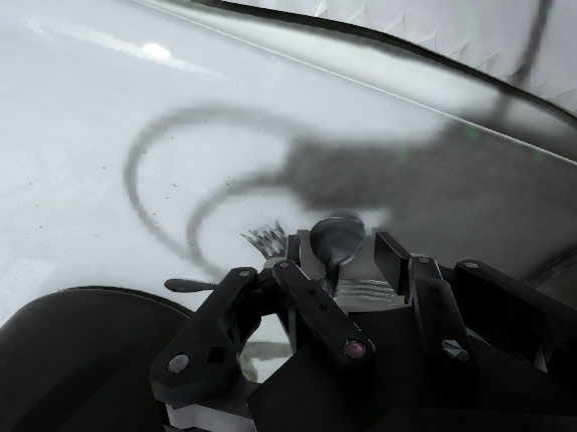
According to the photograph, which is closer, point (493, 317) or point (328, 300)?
point (328, 300)

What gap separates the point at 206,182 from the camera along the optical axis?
0.160 m

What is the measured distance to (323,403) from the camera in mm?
62

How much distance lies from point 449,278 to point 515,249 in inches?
5.22

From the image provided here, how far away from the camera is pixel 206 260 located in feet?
0.665

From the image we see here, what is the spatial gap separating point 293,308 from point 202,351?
0.035m

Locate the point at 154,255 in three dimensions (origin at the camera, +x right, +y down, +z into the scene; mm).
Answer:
(-104, 31, 199)

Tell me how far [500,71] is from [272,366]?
348mm

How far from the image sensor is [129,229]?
18.3cm

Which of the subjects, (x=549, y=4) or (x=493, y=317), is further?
(x=549, y=4)

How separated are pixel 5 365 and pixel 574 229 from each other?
1.288ft

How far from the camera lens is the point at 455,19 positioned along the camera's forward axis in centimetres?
13.8

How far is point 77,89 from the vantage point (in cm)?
12.8

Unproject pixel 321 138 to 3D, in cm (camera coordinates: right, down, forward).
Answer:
(1.8, -4.3, 14.4)

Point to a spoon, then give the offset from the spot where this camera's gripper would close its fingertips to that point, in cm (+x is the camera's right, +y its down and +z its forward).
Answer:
(329, 233), offset (-0.2, -0.6, 1.6)

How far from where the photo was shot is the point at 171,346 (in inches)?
3.02

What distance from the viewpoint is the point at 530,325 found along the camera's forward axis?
8.8 cm

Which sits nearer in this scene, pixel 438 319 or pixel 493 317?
pixel 438 319
